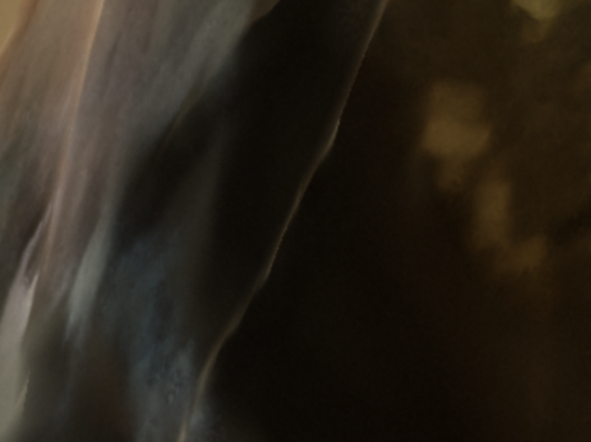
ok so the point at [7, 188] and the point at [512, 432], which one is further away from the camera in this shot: The point at [7, 188].
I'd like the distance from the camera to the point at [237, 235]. 559 millimeters.
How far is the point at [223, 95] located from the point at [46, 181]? 48 millimeters.
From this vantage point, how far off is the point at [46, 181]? 605 millimeters.
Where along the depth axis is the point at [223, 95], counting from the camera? 564 millimeters.
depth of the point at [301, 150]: 552 millimeters.
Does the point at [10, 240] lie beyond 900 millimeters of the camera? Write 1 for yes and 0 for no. 0
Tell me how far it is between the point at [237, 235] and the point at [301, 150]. 14 millimeters.
